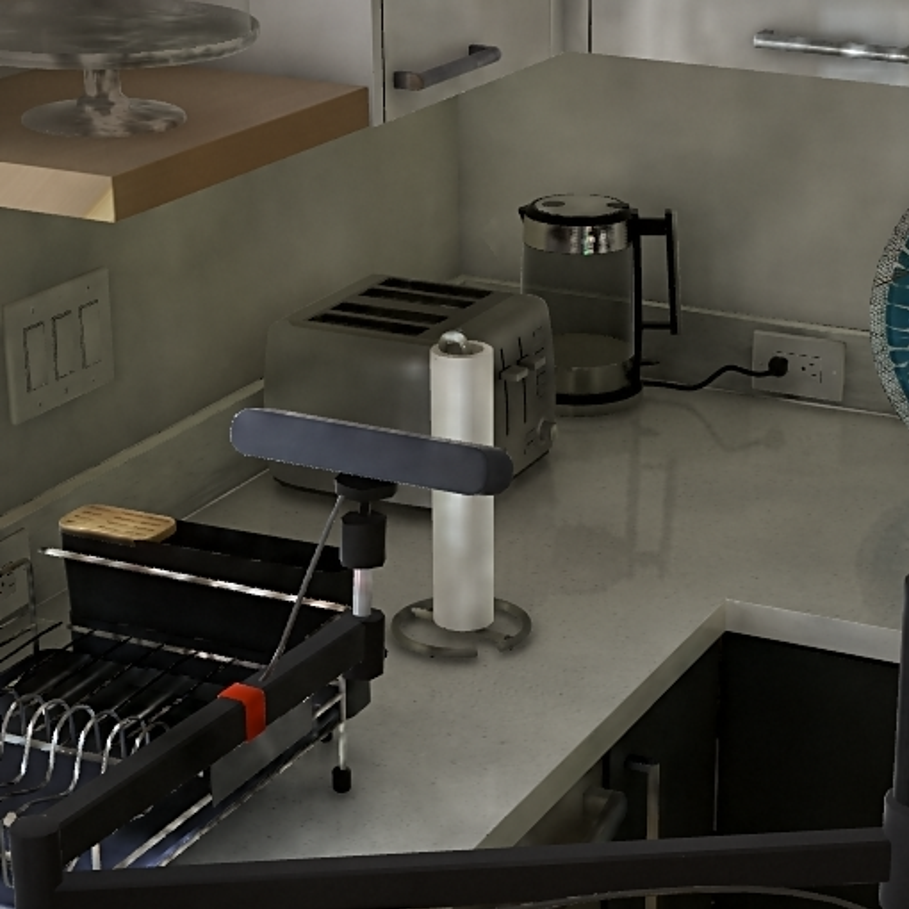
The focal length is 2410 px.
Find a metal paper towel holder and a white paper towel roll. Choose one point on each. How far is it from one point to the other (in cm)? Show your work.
Metal paper towel holder: pixel (423, 612), depth ~ 244.4 cm
White paper towel roll: pixel (473, 555), depth ~ 237.1 cm
Gap in the image plane ~ 8.2 cm
Depth gap = 244.4 - 237.1 = 7.3 cm
Distance = sqrt(gap in the image plane**2 + depth gap**2) = sqrt(8.2**2 + 7.3**2) = 11.0 cm
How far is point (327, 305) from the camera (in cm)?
277.9
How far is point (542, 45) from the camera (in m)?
2.636
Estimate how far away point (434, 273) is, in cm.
320.2
